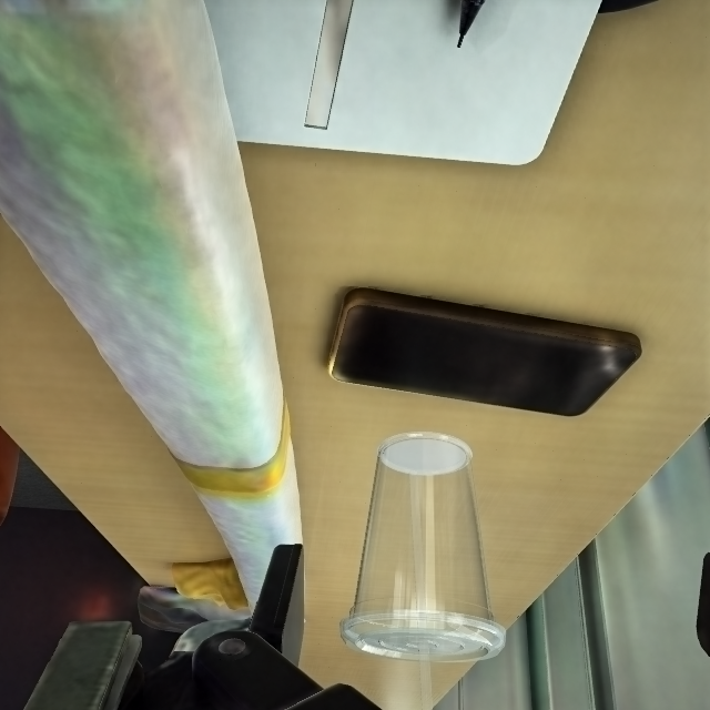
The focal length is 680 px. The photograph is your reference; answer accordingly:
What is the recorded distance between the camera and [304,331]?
0.354 metres

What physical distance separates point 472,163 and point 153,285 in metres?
0.128

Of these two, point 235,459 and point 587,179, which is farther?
point 235,459

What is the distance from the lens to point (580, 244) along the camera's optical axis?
286mm

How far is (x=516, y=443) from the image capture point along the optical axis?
1.461 ft

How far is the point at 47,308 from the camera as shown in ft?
1.155

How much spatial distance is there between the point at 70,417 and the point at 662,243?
1.225 ft

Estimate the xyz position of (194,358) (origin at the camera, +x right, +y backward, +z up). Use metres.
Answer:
(-0.054, -0.230, -0.001)

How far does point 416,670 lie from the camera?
124.5 cm

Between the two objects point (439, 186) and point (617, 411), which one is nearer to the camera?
point (439, 186)

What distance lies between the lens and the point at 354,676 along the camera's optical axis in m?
1.353

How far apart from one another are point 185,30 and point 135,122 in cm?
2.1

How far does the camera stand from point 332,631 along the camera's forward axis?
39.36 inches

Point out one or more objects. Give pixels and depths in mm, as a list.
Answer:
- straw (423, 667): 385 mm
- phone (558, 355): 340 mm

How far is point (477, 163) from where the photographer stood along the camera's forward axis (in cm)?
25.4

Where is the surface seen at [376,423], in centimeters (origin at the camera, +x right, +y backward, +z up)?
(1.4, -43.5, -4.3)

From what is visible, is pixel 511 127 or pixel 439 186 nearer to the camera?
pixel 511 127

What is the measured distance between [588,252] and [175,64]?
7.98 inches
